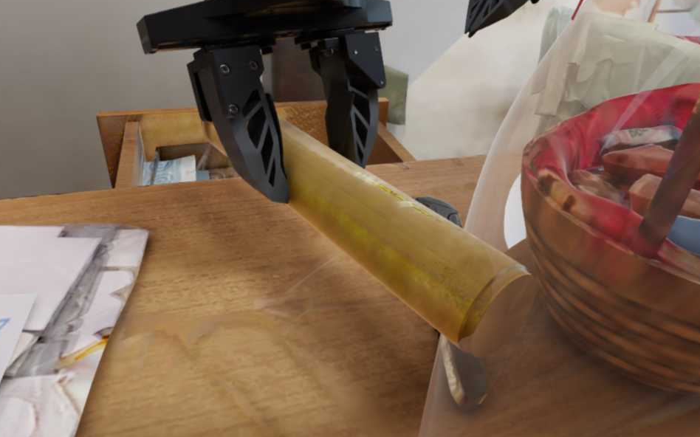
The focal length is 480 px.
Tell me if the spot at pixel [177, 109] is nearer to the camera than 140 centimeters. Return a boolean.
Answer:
True
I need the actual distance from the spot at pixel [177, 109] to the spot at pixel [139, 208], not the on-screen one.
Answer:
Roughly 30.6 centimeters in a straight line.
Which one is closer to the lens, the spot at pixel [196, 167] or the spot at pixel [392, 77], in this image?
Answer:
The closer one is the spot at pixel [196, 167].
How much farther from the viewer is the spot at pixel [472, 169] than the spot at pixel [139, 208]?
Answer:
9.3 centimeters.
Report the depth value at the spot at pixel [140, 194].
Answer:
It's 36.6 centimeters away.
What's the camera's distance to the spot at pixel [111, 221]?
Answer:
The camera is 33.3 centimeters from the spot at pixel [111, 221].
